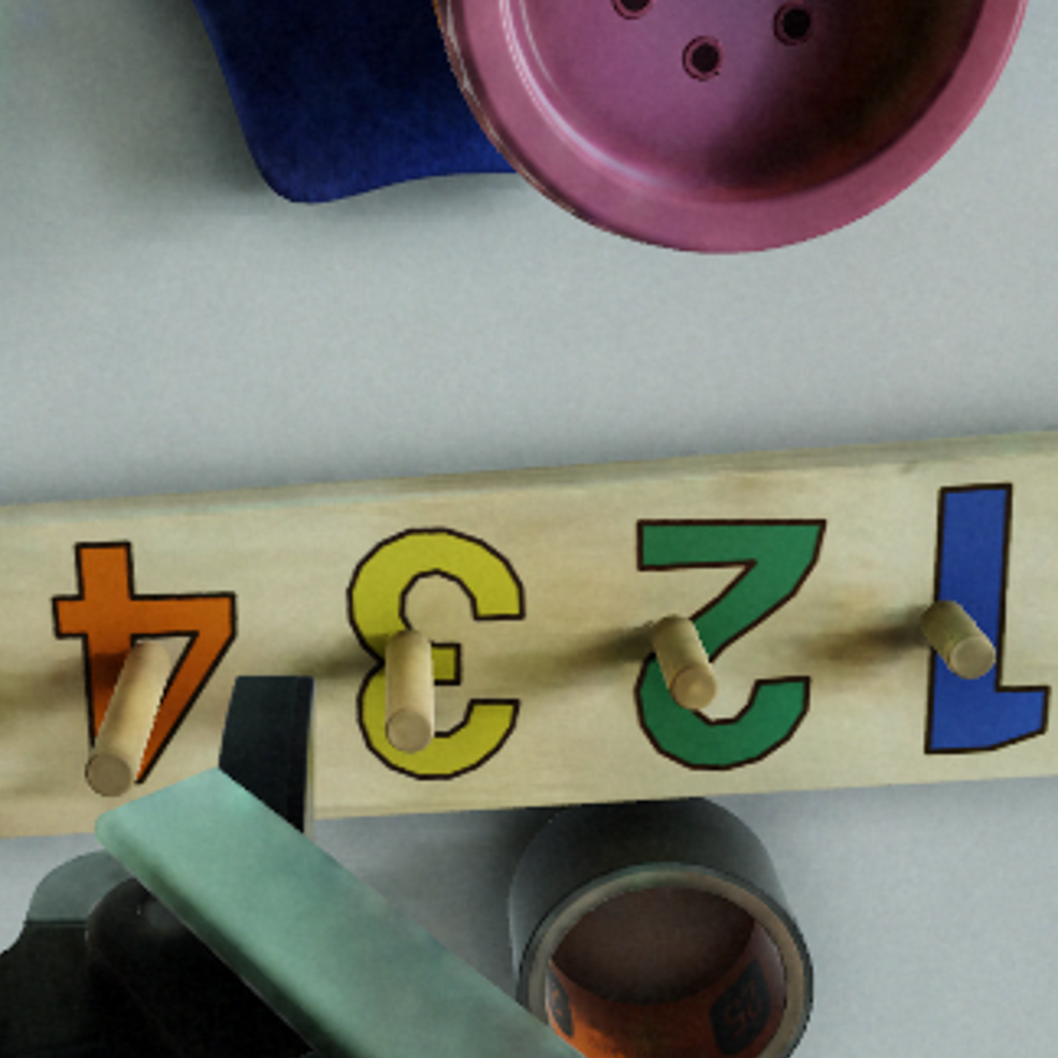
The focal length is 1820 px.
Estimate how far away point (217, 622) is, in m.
0.282
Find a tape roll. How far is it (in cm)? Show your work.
Location: (550, 880)
Endpoints: (516, 969), (805, 945)
Span in pixels = √((805 − 516)² + (969 − 945)²) = 290 px
Physical span ≈ 4.5 cm
Depth = focal length × physical span / span in pixels = 1820 × 4.5 / 290 = 28.2 cm
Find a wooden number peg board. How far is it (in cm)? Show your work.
Location: (906, 651)
Endpoints: (414, 477), (435, 812)
Span in pixels = √((435 − 414)² + (812 − 477)²) = 336 px
Physical span ≈ 5.4 cm
Depth = focal length × physical span / span in pixels = 1820 × 5.4 / 336 = 29.2 cm
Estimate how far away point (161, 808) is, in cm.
11.3
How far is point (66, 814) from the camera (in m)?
0.294
